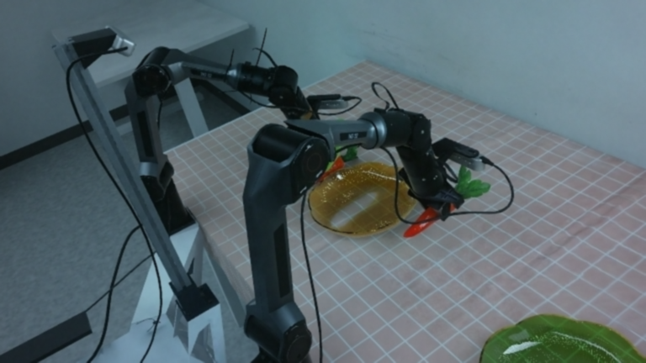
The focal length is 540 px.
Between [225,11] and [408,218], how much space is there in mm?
2062

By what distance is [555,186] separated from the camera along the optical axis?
1149 millimetres

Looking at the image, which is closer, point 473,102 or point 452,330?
point 452,330

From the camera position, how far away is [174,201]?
1.267 metres

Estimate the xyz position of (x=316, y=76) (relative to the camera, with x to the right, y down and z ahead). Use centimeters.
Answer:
(-2.7, -44.2, 227.4)

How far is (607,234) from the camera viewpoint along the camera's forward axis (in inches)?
39.67

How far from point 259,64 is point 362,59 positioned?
1007 mm

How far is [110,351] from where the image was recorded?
115.2 cm

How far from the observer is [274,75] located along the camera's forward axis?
3.554 feet

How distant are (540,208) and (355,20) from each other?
995mm

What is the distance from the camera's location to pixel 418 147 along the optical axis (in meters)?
0.877

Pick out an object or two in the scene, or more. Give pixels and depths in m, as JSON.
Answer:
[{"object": "amber clear plate", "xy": [336, 198], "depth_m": 1.257}]

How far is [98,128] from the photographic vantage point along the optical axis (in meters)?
0.824

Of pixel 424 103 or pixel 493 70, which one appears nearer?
pixel 493 70

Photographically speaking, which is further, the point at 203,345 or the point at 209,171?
the point at 209,171

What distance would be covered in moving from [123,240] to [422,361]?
2046 millimetres

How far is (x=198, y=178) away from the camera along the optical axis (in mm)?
1460

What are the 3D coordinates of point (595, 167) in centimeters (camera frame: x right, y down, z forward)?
(59.2, -3.0, 117.2)
